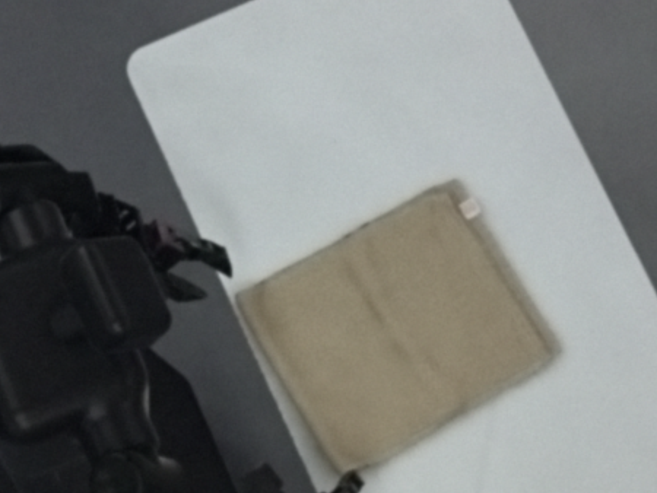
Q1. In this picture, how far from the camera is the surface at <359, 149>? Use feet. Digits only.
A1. 15.1

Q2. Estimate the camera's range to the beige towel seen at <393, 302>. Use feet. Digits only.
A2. 14.8

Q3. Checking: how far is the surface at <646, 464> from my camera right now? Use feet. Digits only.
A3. 14.5

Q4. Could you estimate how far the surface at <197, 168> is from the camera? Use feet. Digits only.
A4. 15.1

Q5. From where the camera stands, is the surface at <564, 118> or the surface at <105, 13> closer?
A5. surface at <564, 118>

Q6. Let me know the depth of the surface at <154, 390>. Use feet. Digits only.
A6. 16.4

